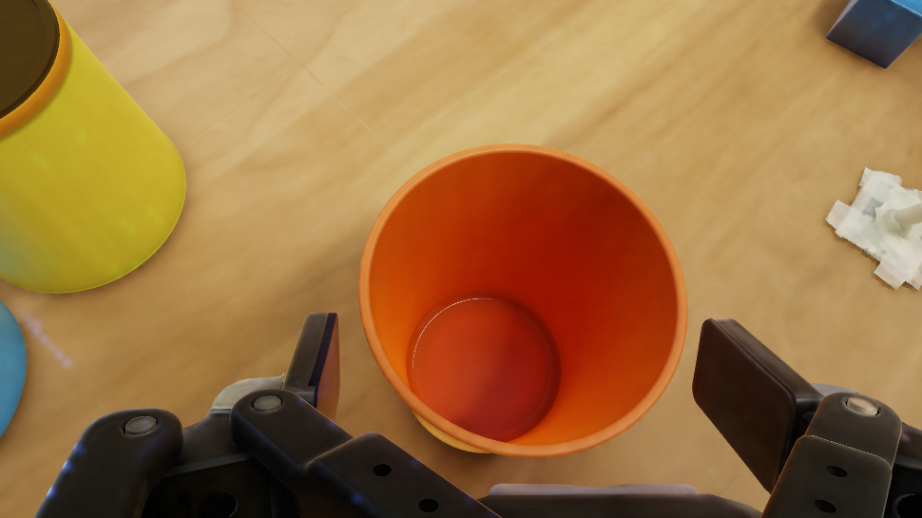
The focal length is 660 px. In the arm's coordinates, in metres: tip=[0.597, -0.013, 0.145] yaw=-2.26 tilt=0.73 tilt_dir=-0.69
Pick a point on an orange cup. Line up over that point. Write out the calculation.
Orange cup: pixel (534, 295)
Where the gripper would land: (483, 380)
Offset right in the image ≈ 0.018 m
Offset up in the image ≈ 0.027 m
Image right, in the arm's axes = (cos(yaw), sin(yaw)) = (cos(-2.26), sin(-2.26)) = (-0.636, -0.772)
Image up, in the arm's axes = (-sin(yaw), cos(yaw)) = (0.772, -0.636)
Move = offset right × image right + offset up × image up = 0.018 × (-0.636, -0.772) + 0.027 × (0.772, -0.636) = (0.009, -0.031) m
Goal = tip + move = (0.597, -0.013) + (0.009, -0.031) = (0.606, -0.044) m
Length of the move = √(0.009² + (-0.031)²) = 0.032 m
Lined up already (within 0.02 m)? 0.032 ≥ 0.02, so no
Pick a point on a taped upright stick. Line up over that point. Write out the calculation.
Taped upright stick: pixel (884, 236)
Where the gripper would land: (483, 380)
Offset right in the image ≈ 0.160 m
Offset up in the image ≈ 0.059 m
Image right, in the arm's axes = (cos(yaw), sin(yaw)) = (cos(-2.26), sin(-2.26)) = (-0.636, -0.772)
Image up, in the arm's axes = (-sin(yaw), cos(yaw)) = (0.772, -0.636)
Move = offset right × image right + offset up × image up = 0.160 × (-0.636, -0.772) + 0.059 × (0.772, -0.636) = (-0.056, -0.161) m
Goal = tip + move = (0.597, -0.013) + (-0.056, -0.161) = (0.541, -0.174) m
Length of the move = √((-0.056)² + (-0.161)²) = 0.170 m
Lined up already (within 0.02 m)? 0.170 ≥ 0.02, so no
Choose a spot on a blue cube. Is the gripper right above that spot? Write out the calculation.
Blue cube: pixel (868, 27)
Where the gripper would land: (483, 380)
Offset right in the image ≈ 0.173 m
Offset up in the image ≈ 0.154 m
Image right, in the arm's axes = (cos(yaw), sin(yaw)) = (cos(-2.26), sin(-2.26)) = (-0.636, -0.772)
Image up, in the arm's axes = (-sin(yaw), cos(yaw)) = (0.772, -0.636)
Move = offset right × image right + offset up × image up = 0.173 × (-0.636, -0.772) + 0.154 × (0.772, -0.636) = (0.009, -0.231) m
Goal = tip + move = (0.597, -0.013) + (0.009, -0.231) = (0.606, -0.244) m
Length of the move = √(0.009² + (-0.231)²) = 0.231 m
Lined up (within 0.02 m)? 0.231 ≥ 0.02, so no
